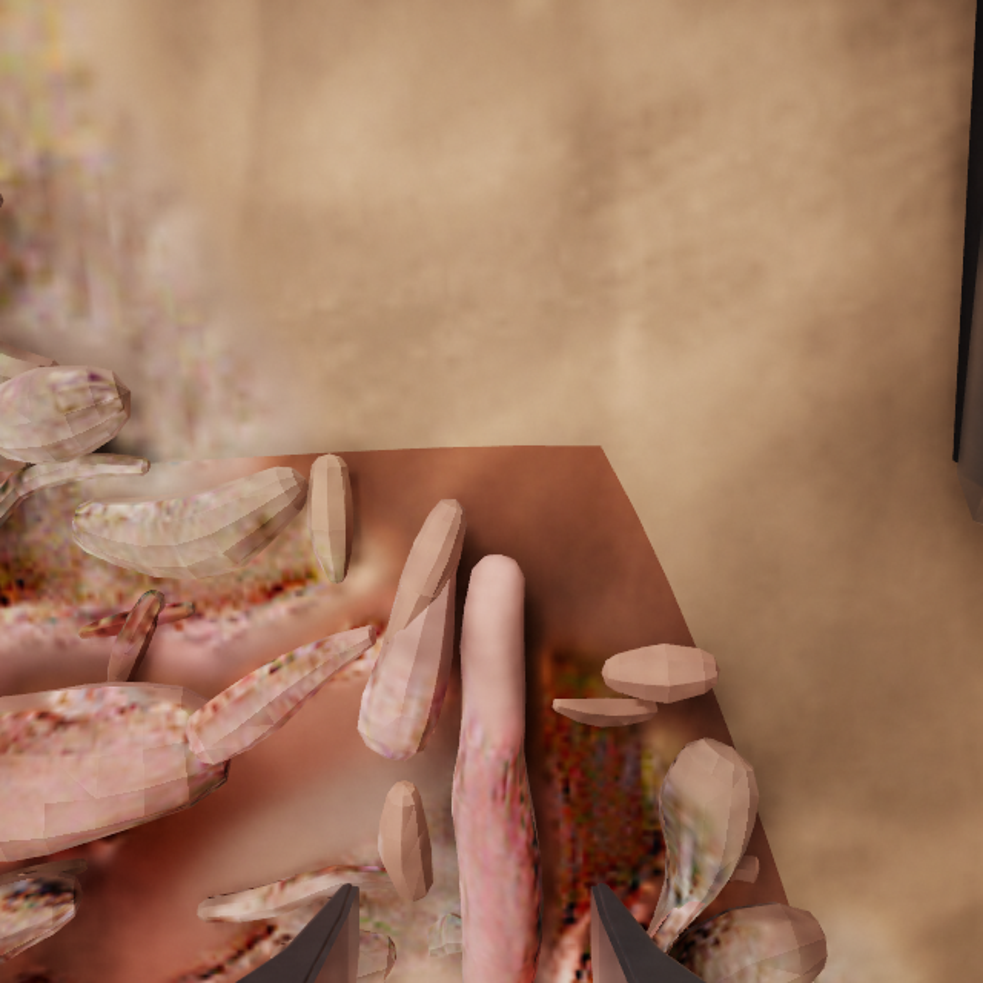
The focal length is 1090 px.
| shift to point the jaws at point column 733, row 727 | 5 cm right / 3 cm up |
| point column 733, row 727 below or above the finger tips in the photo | Above |
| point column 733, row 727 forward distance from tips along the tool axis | 1 cm |
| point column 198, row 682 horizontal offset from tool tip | 5 cm left |
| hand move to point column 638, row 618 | 3 cm right / 5 cm up / 1 cm forward |
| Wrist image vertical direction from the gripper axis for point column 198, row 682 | Up |
